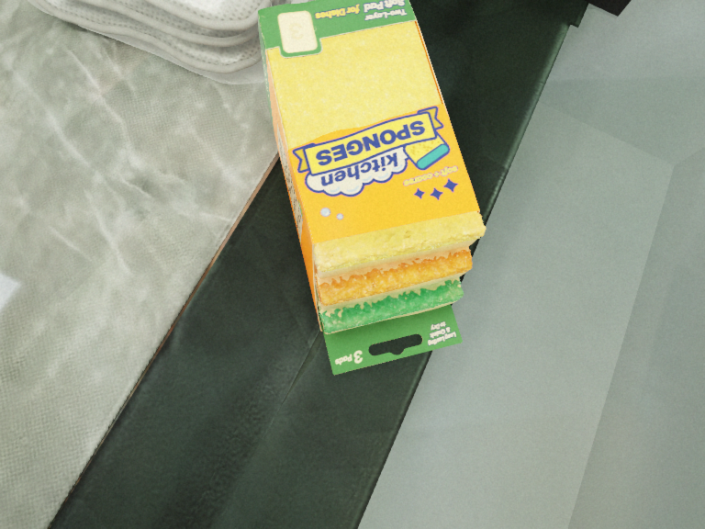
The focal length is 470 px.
Operator: Which object, pixel (12, 108) or the cleaning sponge pack at (367, 84), has more distance to the camera?
Robot: pixel (12, 108)
Operator: In this photo, does pixel (168, 234) lie less than 10cm from the point the shot was taken from? (Y/N)
Robot: N
Operator: camera to pixel (151, 446) distance pls
Robot: 21.3cm
Operator: How far away from the viewer does pixel (392, 400) sit?
Robot: 22.9cm
Operator: Where along the depth axis is pixel (459, 343), counting from the camera?
Robot: 23.9cm
Operator: Give me the depth of pixel (209, 330).
Robot: 23.0cm
Operator: Depth estimate for pixel (106, 490), please.
Robot: 20.6cm
Operator: Estimate the real-world distance between the cleaning sponge pack at (367, 84) and pixel (392, 400).
Robot: 14.8cm
